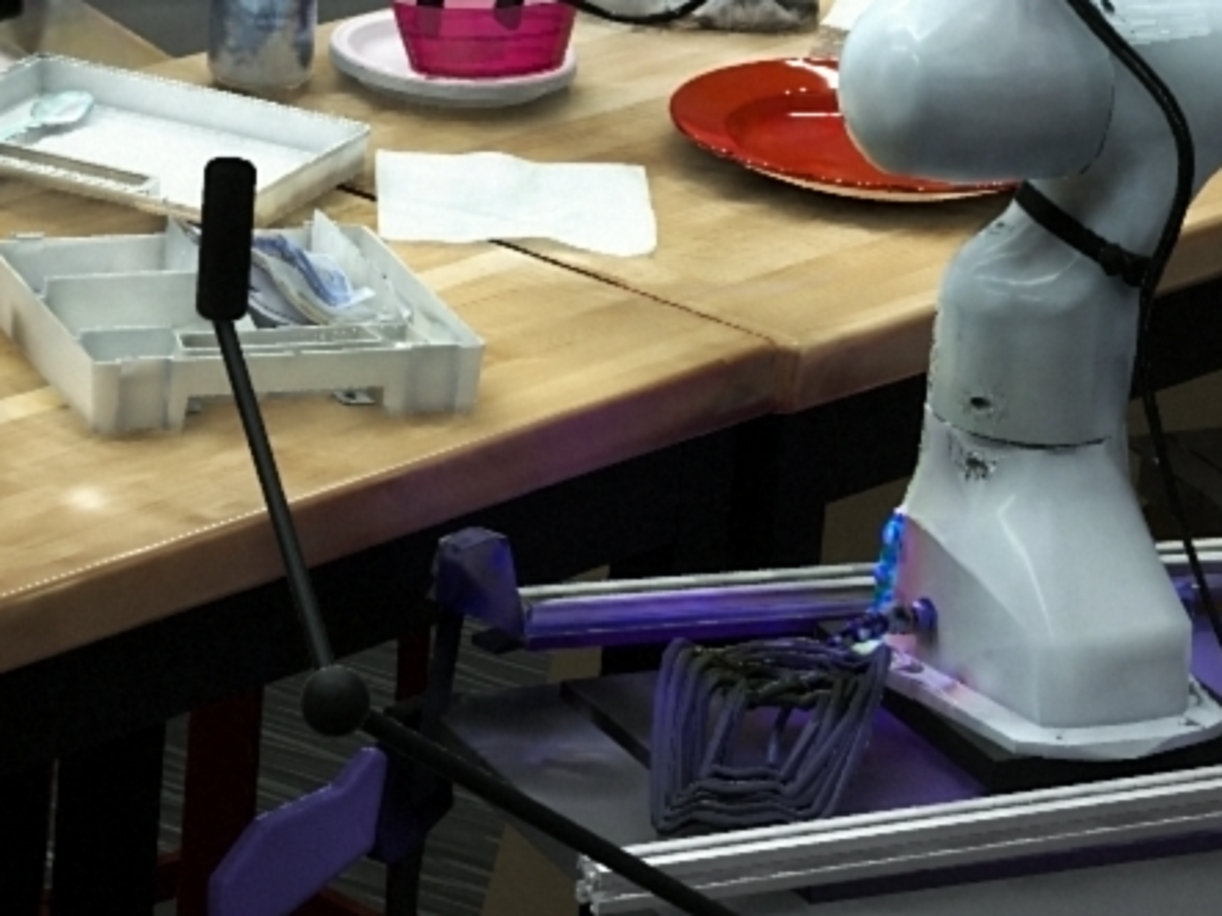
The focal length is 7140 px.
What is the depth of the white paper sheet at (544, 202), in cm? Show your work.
Real span ~ 16.6 cm
Endpoints: (377, 191), (653, 210)
Apparent span = sqrt((653 - 377)**2 + (210 - 191)**2) = 277 px
Depth = focal length * real span / apparent span = 7140 * 16.6 / 277 = 427.9 cm
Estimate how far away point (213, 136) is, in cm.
435.7
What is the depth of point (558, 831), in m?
3.442
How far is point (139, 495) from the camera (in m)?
3.775
